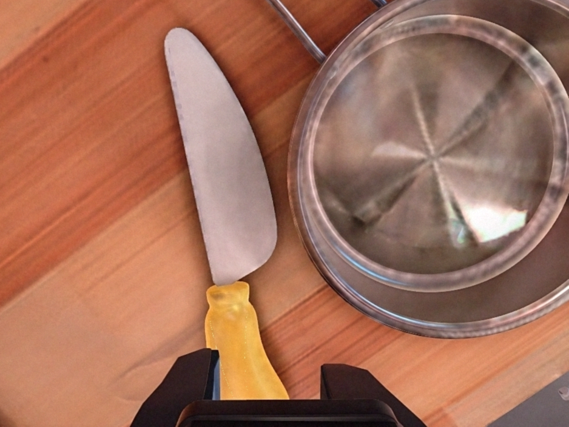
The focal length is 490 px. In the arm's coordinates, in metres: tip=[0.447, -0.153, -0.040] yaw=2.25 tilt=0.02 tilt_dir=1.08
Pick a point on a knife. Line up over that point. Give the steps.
Knife: pixel (231, 166)
Going straight down, the gripper lands at: (267, 332)
Gap right in the image ≈ -0.012 m
Gap up in the image ≈ 0.057 m
Image right, in the arm's axes = (cos(yaw), sin(yaw)) = (cos(2.25), sin(2.25)) = (-0.628, 0.778)
Image up, in the arm's axes = (-sin(yaw), cos(yaw)) = (-0.778, -0.628)
Move = gap right × image right + gap up × image up = -0.012 × (-0.628, 0.778) + 0.057 × (-0.778, -0.628) = (-0.037, -0.045) m
New position = tip + move = (0.447, -0.153) + (-0.037, -0.045) = (0.410, -0.198) m
Distance to move = √((-0.037)² + (-0.045)²) = 0.058 m
Lined up before moving (within 0.02 m)? 0.058 ≥ 0.02, so no
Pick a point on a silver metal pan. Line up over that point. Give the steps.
Silver metal pan: pixel (386, 222)
Going straight down, the gripper lands at: (267, 332)
Gap right in the image ≈ 0.039 m
Gap up in the image ≈ 0.038 m
Image right, in the arm's axes = (cos(yaw), sin(yaw)) = (cos(2.25), sin(2.25)) = (-0.628, 0.778)
Image up, in the arm's axes = (-sin(yaw), cos(yaw)) = (-0.778, -0.628)
Move = gap right × image right + gap up × image up = 0.039 × (-0.628, 0.778) + 0.038 × (-0.778, -0.628) = (-0.054, 0.006) m
New position = tip + move = (0.447, -0.153) + (-0.054, 0.006) = (0.393, -0.147) m
Distance to move = √((-0.054)² + 0.006²) = 0.054 m
Lined up before moving (within 0.02 m)? 0.054 ≥ 0.02, so no
